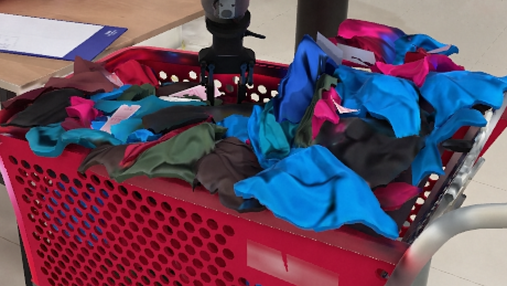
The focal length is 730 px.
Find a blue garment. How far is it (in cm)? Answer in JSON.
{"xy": [335, 193], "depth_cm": 89.4}
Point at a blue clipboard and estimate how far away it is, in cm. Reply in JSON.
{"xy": [76, 39], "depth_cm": 170.9}
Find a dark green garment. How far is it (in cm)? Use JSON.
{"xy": [176, 149], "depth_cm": 104.9}
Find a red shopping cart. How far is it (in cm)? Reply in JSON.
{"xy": [378, 266], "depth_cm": 94.2}
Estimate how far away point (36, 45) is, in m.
1.657
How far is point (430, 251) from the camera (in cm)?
85.5
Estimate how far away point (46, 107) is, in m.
1.196
